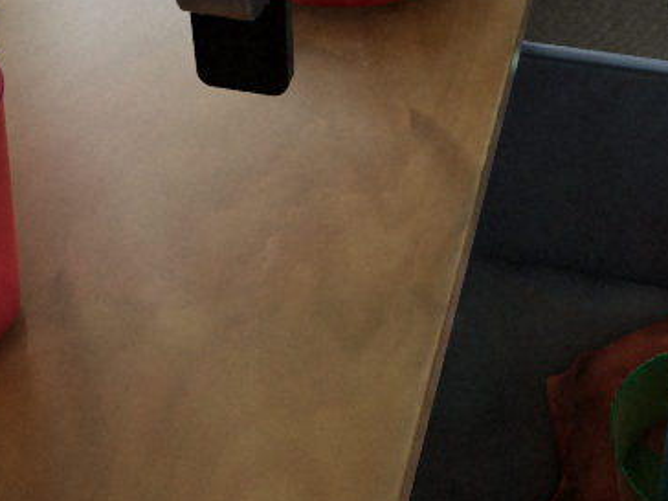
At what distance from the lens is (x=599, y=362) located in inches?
25.14

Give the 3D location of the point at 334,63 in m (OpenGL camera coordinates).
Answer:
(0.000, 0.078, -0.486)

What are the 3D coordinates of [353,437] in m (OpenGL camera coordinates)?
(0.006, -0.054, -0.344)

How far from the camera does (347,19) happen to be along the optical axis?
51.1 cm

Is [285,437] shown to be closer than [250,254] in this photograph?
Yes

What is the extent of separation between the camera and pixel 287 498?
32.8cm

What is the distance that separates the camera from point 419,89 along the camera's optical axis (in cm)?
47.2

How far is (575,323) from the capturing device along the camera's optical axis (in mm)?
688

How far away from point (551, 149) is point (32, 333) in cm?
37.2

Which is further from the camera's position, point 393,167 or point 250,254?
point 393,167

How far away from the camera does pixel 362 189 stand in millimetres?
426

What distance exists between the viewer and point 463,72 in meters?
0.48

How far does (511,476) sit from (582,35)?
1.34 metres

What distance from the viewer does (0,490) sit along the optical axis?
0.33 m

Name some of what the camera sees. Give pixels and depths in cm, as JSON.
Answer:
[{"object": "green bowl", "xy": [630, 404], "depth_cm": 58.2}]

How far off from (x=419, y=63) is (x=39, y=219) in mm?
170

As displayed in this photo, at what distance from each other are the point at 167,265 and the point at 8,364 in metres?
0.06

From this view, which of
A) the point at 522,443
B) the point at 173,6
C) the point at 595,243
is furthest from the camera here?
the point at 595,243
